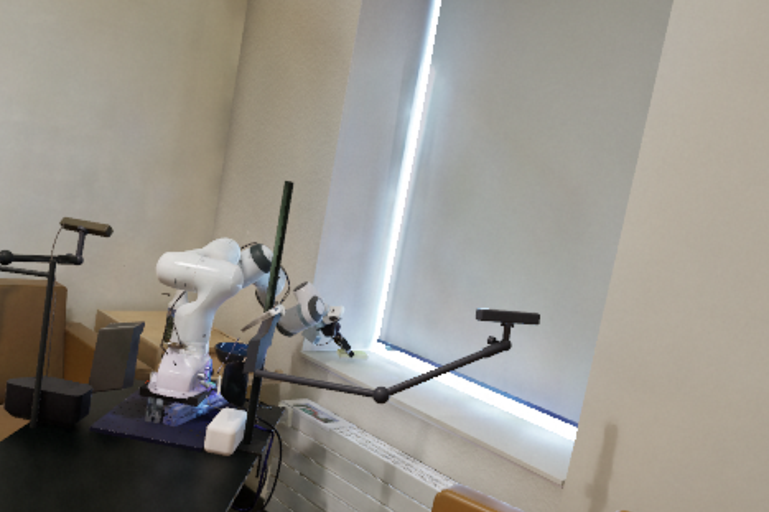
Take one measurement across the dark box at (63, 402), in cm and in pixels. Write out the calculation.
True size ≈ 13.0 cm
Edge pixels: (39, 398), (90, 407)
Size in the image = √((90 − 39)² + (407 − 398)²) = 52 px
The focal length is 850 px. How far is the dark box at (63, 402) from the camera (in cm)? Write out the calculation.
Depth = focal length × true size / size in the image = 850 × 13.0 / 52 = 212.5 cm
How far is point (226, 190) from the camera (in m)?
3.798
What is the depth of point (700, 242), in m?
2.170
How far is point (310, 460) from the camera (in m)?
3.107
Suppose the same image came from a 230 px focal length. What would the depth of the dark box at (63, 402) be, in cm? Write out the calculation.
Depth = focal length × true size / size in the image = 230 × 13.0 / 52 = 57.5 cm
